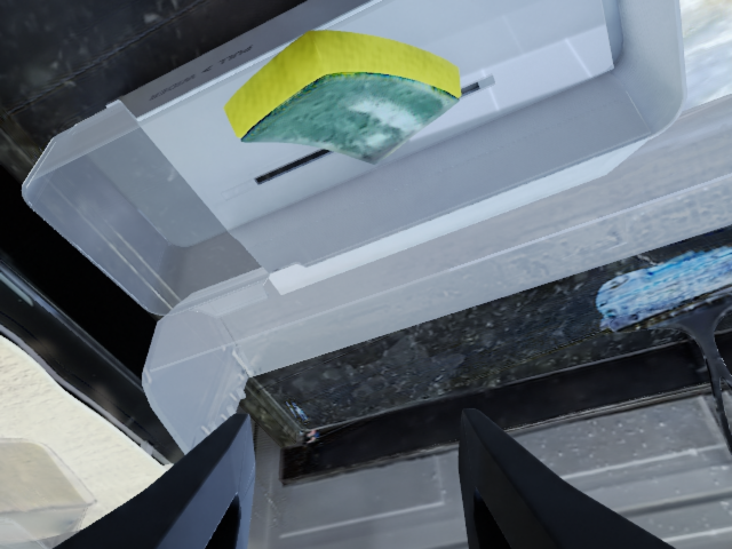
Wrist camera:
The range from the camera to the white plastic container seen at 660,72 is 32 cm.
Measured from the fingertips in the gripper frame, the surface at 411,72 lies 3 cm right, 4 cm up and 23 cm forward.
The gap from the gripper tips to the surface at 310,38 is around 20 cm.
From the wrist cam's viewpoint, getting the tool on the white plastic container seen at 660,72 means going up.
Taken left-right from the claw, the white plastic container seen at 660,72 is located 17 cm right.
